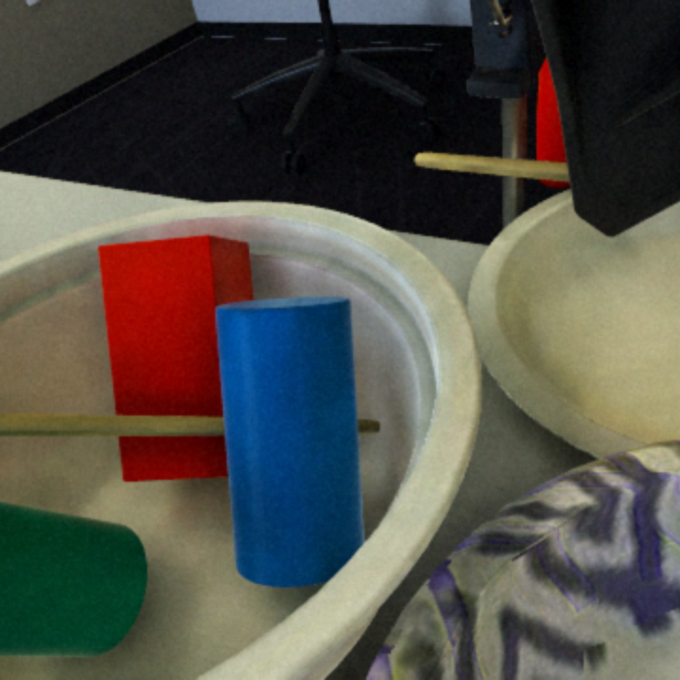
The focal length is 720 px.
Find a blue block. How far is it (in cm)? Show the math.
Pixel: (312, 484)
Endpoints: (282, 298), (302, 585)
Apparent size = sqrt((302 - 282)**2 + (585 - 298)**2) = 288 px
Real size ~ 6.0 cm
Distance from the camera = focal length * real size / apparent size = 720 * 6.0 / 288 = 15.0 cm
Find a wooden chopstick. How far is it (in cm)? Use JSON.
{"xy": [153, 425], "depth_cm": 16.8}
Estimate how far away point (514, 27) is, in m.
0.225
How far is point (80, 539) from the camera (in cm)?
15.2
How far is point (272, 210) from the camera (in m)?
0.200
